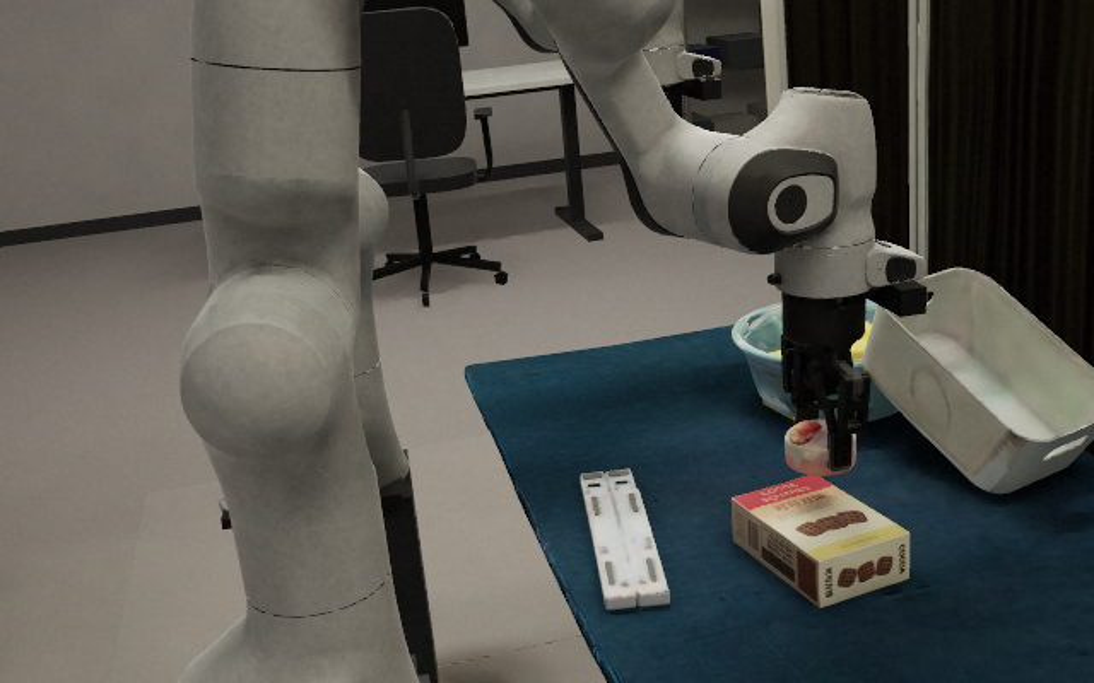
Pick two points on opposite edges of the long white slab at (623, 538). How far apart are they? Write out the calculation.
Physical size: about 6.2 cm
Edge pixels: (593, 545), (652, 533)
Size in the image = sqrt((652 - 593)^2 + (545 - 533)^2) = 60 px
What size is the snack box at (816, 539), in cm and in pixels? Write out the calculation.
Physical size: about 16.5 cm
Edge pixels: (743, 495), (890, 585)
Size in the image = sqrt((890 - 743)^2 + (585 - 495)^2) = 172 px
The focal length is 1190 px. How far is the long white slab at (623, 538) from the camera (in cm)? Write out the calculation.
Distance = focal length * physical size / size in the image = 1190 * 6.2 / 60 = 123.0 cm
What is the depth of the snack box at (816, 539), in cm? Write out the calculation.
Distance = focal length * physical size / size in the image = 1190 * 16.5 / 172 = 114.2 cm
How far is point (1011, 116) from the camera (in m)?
1.582
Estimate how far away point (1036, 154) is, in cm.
152.5
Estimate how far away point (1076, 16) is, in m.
1.398
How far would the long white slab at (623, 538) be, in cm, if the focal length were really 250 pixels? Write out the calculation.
Distance = focal length * physical size / size in the image = 250 * 6.2 / 60 = 25.8 cm
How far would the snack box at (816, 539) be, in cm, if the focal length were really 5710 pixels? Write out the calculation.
Distance = focal length * physical size / size in the image = 5710 * 16.5 / 172 = 547.8 cm
